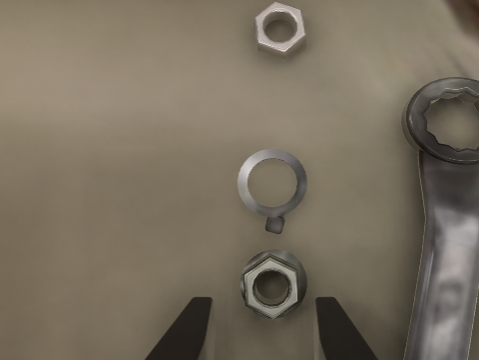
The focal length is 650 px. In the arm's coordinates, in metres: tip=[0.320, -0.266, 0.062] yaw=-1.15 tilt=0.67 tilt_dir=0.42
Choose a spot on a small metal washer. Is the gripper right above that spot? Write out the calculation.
Small metal washer: pixel (274, 224)
Spot straight below the gripper: (264, 312)
Offset right in the picture ≈ 0.002 m
Offset up in the picture ≈ 0.019 m
Picture right, in the arm's axes = (cos(yaw), sin(yaw)) = (cos(-1.15), sin(-1.15)) = (0.408, -0.913)
Picture up, in the arm's axes = (-sin(yaw), cos(yaw)) = (0.913, 0.408)
Move = offset right * picture right + offset up * picture up = 0.002 * (0.408, -0.913) + 0.019 * (0.913, 0.408) = (0.018, 0.006) m
Target = tip + move = (0.320, -0.266) + (0.018, 0.006) = (0.338, -0.260) m
Length of the move = sqrt(0.018^2 + 0.006^2) = 0.019 m
Lined up (within 0.02 m)? 0.019 < 0.02, so yes
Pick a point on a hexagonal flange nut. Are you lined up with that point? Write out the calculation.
Hexagonal flange nut: pixel (295, 290)
Spot straight below the gripper: (264, 312)
Offset right in the picture ≈ 0.007 m
Offset up in the picture ≈ 0.005 m
Picture right, in the arm's axes = (cos(yaw), sin(yaw)) = (cos(-1.15), sin(-1.15)) = (0.408, -0.913)
Picture up, in the arm's axes = (-sin(yaw), cos(yaw)) = (0.913, 0.408)
Move = offset right * picture right + offset up * picture up = 0.007 * (0.408, -0.913) + 0.005 * (0.913, 0.408) = (0.007, -0.004) m
Target = tip + move = (0.320, -0.266) + (0.007, -0.004) = (0.327, -0.270) m
Length of the move = sqrt(0.007^2 + (-0.004)^2) = 0.008 m
Lined up (within 0.02 m)? 0.008 < 0.02, so yes
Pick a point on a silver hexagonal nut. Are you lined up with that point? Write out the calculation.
Silver hexagonal nut: pixel (300, 32)
Spot straight below the gripper: (264, 312)
Offset right in the picture ≈ 0.007 m
Offset up in the picture ≈ 0.063 m
Picture right, in the arm's axes = (cos(yaw), sin(yaw)) = (cos(-1.15), sin(-1.15)) = (0.408, -0.913)
Picture up, in the arm's axes = (-sin(yaw), cos(yaw)) = (0.913, 0.408)
Move = offset right * picture right + offset up * picture up = 0.007 * (0.408, -0.913) + 0.063 * (0.913, 0.408) = (0.060, 0.019) m
Target = tip + move = (0.320, -0.266) + (0.060, 0.019) = (0.380, -0.247) m
Length of the move = sqrt(0.060^2 + 0.019^2) = 0.063 m
Lined up (within 0.02 m)? 0.063 >= 0.02, so no
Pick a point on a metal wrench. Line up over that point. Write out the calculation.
Metal wrench: pixel (440, 170)
Spot straight below the gripper: (264, 312)
Offset right in the picture ≈ 0.038 m
Offset up in the picture ≈ 0.030 m
Picture right, in the arm's axes = (cos(yaw), sin(yaw)) = (cos(-1.15), sin(-1.15)) = (0.408, -0.913)
Picture up, in the arm's axes = (-sin(yaw), cos(yaw)) = (0.913, 0.408)
Move = offset right * picture right + offset up * picture up = 0.038 * (0.408, -0.913) + 0.030 * (0.913, 0.408) = (0.043, -0.022) m
Target = tip + move = (0.320, -0.266) + (0.043, -0.022) = (0.363, -0.288) m
Length of the move = sqrt(0.043^2 + (-0.022)^2) = 0.048 m
Lined up before moving (within 0.02 m)? 0.048 >= 0.02, so no
